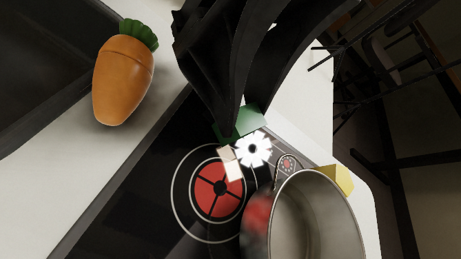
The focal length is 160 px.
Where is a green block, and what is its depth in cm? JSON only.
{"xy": [244, 123], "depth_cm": 14.4}
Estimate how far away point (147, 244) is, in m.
0.113
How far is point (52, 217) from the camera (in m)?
0.097
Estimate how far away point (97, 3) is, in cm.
15.0
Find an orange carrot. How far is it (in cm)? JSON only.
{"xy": [113, 91], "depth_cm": 10.9}
